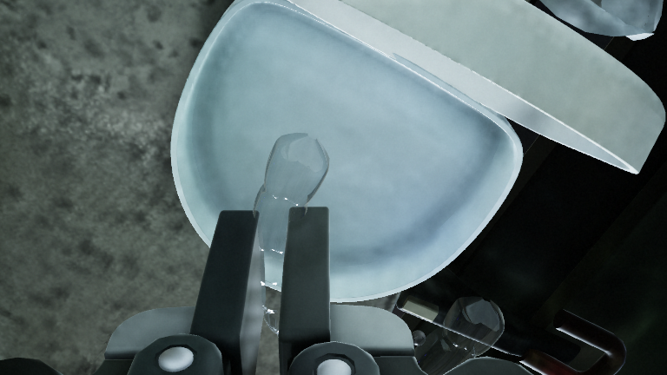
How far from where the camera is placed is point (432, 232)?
0.21m

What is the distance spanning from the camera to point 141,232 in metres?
0.21

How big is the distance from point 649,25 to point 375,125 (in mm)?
86

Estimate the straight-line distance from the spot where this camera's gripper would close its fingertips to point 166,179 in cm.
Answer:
7.0

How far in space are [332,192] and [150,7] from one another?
64 mm

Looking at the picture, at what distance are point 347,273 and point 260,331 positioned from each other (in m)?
0.07

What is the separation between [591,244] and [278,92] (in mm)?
204

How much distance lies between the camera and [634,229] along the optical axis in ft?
1.07

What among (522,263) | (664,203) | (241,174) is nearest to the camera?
(241,174)

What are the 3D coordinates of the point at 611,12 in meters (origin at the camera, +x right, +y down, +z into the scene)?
(0.070, -0.044, 0.197)

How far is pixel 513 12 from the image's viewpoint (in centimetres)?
10.9

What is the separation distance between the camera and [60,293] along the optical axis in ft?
0.73

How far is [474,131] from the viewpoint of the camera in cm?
19.7

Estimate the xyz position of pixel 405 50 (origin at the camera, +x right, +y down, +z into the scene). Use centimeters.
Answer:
(1.6, -3.0, 17.4)

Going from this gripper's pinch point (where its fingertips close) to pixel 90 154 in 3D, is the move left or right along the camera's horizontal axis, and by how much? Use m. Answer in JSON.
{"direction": "left", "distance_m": 0.052}

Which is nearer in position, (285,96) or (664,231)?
(285,96)

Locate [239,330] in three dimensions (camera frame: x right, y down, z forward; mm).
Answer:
(-13, 20, 111)

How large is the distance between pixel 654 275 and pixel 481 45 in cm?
26.1

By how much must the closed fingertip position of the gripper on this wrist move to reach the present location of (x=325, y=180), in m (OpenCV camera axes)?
(0.008, -0.014, 0.057)

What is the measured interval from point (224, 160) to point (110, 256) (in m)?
0.05

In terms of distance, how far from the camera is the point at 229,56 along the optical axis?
7.38 inches

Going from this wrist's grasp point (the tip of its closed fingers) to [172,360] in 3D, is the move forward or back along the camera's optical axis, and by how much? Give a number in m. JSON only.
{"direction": "back", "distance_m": 0.047}

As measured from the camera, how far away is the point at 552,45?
11.0 cm

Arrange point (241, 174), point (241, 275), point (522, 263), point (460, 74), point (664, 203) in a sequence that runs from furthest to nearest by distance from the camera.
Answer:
point (522, 263), point (664, 203), point (241, 174), point (460, 74), point (241, 275)

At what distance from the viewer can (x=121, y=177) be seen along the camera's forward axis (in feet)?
0.68

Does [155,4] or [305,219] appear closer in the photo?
[305,219]

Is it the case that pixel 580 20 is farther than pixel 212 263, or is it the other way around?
pixel 580 20
